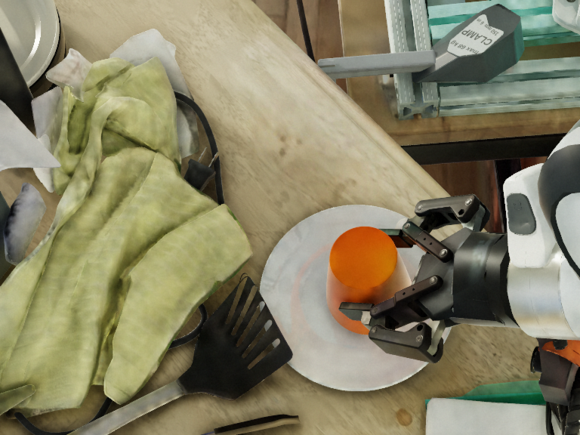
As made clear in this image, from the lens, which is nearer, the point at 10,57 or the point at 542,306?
the point at 542,306

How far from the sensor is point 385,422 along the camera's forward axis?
114.0 centimetres

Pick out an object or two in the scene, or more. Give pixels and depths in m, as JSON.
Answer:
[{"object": "black slotted turner", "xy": [229, 367], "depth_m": 1.154}, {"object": "green cloth", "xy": [155, 246], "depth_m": 1.163}]

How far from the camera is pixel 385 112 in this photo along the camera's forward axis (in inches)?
52.83

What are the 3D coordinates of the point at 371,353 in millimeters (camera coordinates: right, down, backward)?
(71, 117, -1159)

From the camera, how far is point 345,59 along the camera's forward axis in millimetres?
1302

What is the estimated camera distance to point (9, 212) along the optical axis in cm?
113.3

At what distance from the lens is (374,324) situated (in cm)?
108.5

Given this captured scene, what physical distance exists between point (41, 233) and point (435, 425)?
39.7 cm

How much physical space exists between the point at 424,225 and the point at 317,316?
0.133m

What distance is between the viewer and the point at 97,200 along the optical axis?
1.145 meters

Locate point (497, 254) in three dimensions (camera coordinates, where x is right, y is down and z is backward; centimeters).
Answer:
(15.5, 2.8, -100.4)

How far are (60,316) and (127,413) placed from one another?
0.327 feet

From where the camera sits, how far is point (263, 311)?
1140 mm

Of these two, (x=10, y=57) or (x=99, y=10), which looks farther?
(x=99, y=10)

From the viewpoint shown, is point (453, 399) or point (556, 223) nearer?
point (556, 223)

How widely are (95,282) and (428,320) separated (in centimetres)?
28.9

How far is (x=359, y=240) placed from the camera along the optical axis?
1103 mm
